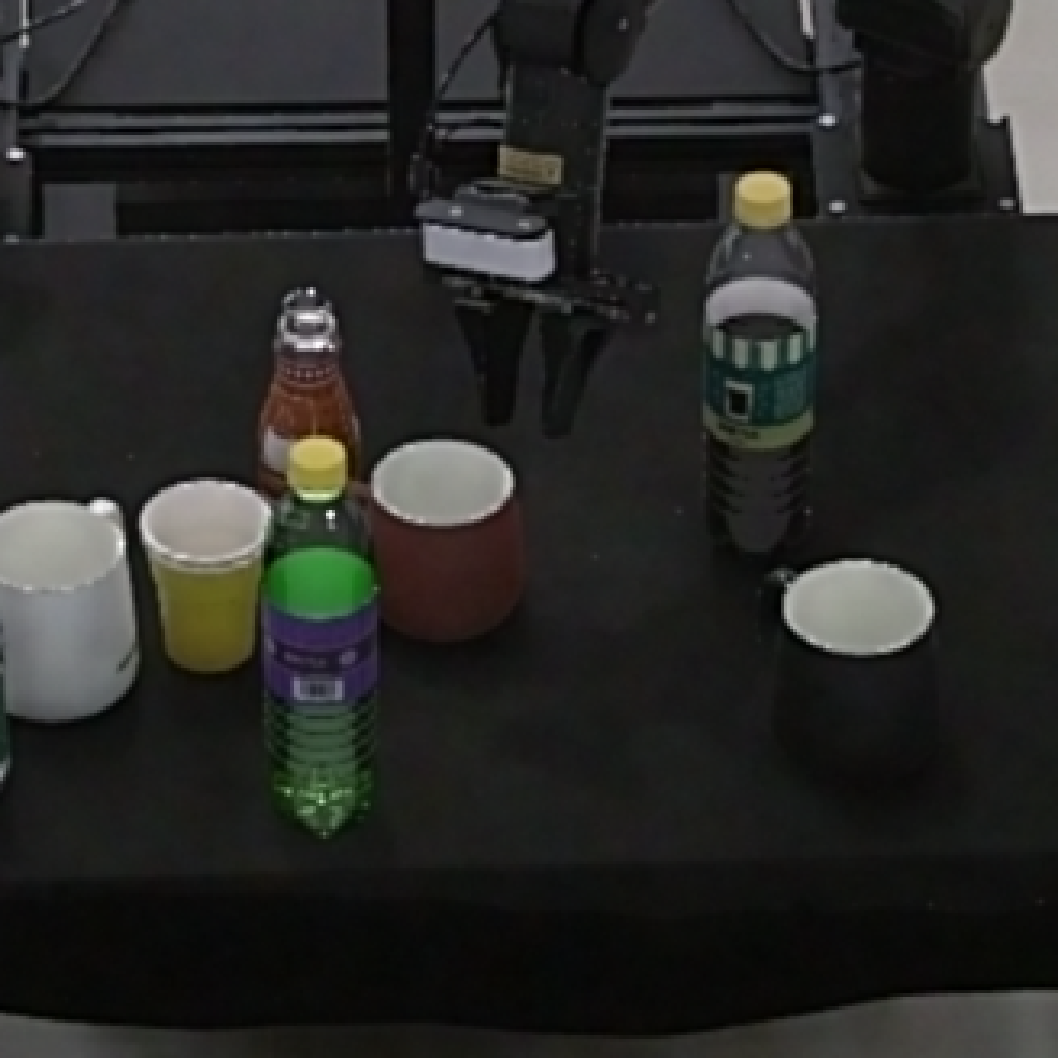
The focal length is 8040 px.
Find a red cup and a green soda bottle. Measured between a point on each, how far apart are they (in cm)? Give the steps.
Red cup: pixel (443, 588), depth ≈ 449.9 cm
Green soda bottle: pixel (301, 598), depth ≈ 429.5 cm
Offset in the image plane ≈ 8.2 cm
Depth offset = 449.9 - 429.5 = 20.4 cm
Distance = √(offset in the image plane² + depth offset²) = √(8.2² + 20.4²) = 22.0 cm
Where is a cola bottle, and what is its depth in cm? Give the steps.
Pixel: (756, 466)
Edge pixels: (703, 382), (812, 382)
Size in the image = 812 - 703 = 109 px
Actual size ≈ 6.1 cm
Distance = focal length × actual size / size in the image = 8040 × 6.1 / 109 = 449.9 cm
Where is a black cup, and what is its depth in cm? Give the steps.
Pixel: (830, 675)
Edge pixels: (839, 564), (862, 783)
Size in the image = √((862 - 839)² + (783 - 564)²) = 220 px
Actual size ≈ 12.2 cm
Distance = focal length × actual size / size in the image = 8040 × 12.2 / 220 = 445.9 cm
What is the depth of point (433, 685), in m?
4.50
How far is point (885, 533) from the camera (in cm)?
461.1
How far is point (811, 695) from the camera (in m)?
4.40
